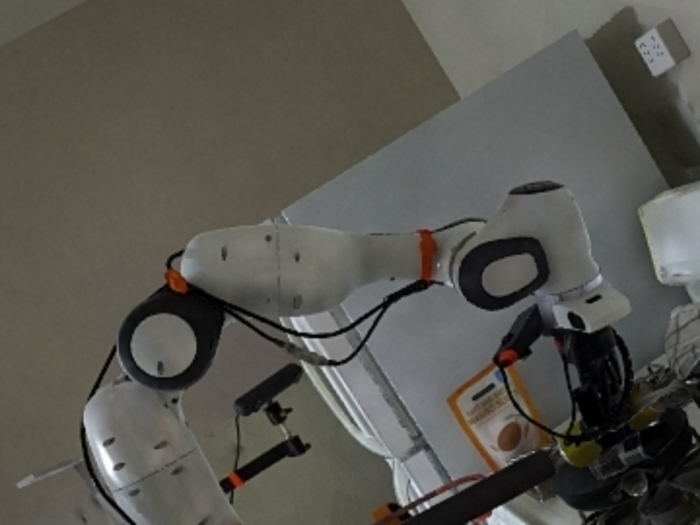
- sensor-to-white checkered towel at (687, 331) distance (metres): 1.2
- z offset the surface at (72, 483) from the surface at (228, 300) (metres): 1.7
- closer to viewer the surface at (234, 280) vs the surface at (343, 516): surface at (234, 280)
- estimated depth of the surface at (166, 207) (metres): 2.9
